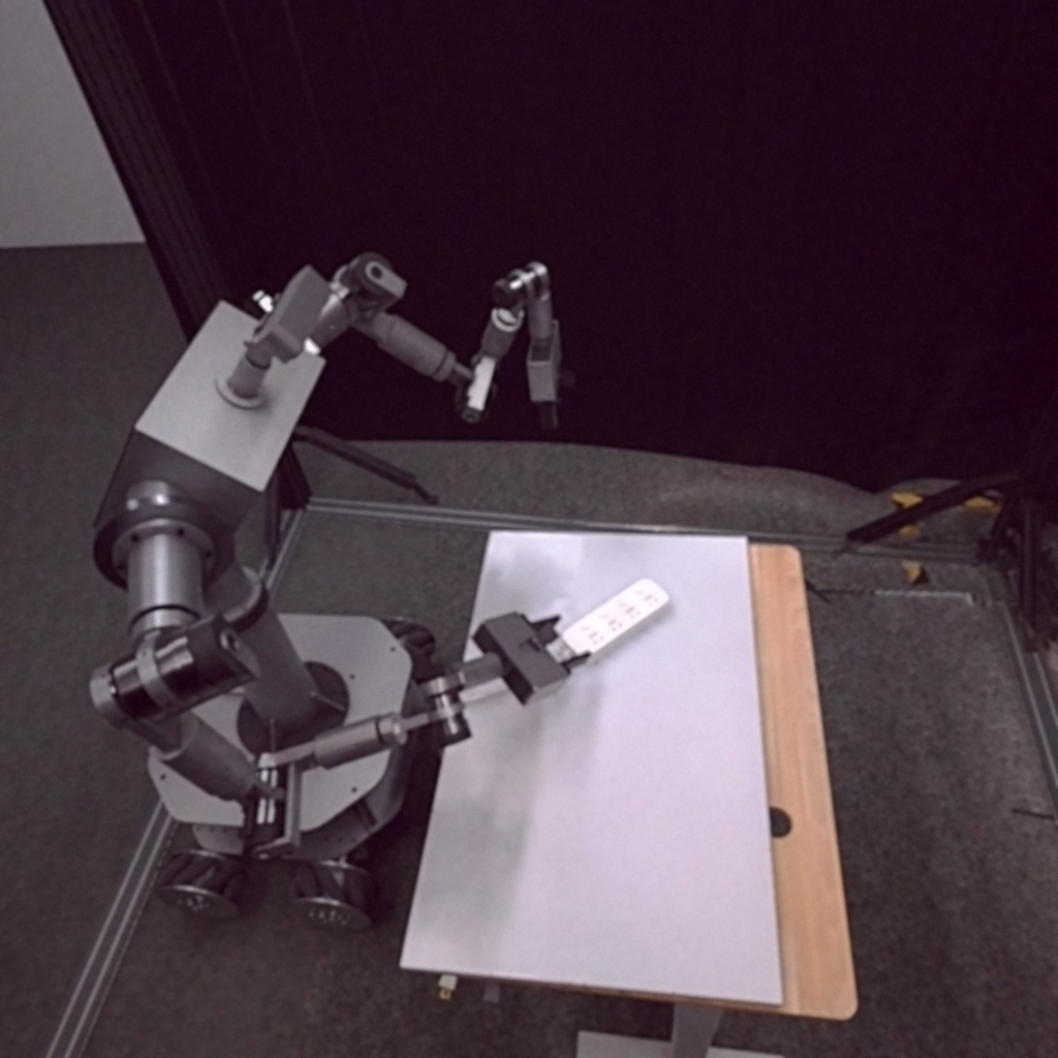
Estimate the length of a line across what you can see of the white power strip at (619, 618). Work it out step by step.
True size ≈ 21.8 cm
Edge pixels: (565, 656), (662, 589)
Size in pixels = √((662 - 565)² + (656 - 589)²) = 118 px
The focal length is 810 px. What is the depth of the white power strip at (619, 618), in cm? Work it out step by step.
Distance from the camera = focal length × true size / size in pixels = 810 × 21.8 / 118 = 149.6 cm
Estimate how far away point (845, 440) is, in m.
2.456
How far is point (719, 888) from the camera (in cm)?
112.6
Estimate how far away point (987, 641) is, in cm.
208.2
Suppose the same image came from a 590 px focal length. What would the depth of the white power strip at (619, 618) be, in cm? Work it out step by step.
Distance from the camera = focal length × true size / size in pixels = 590 × 21.8 / 118 = 109.0 cm
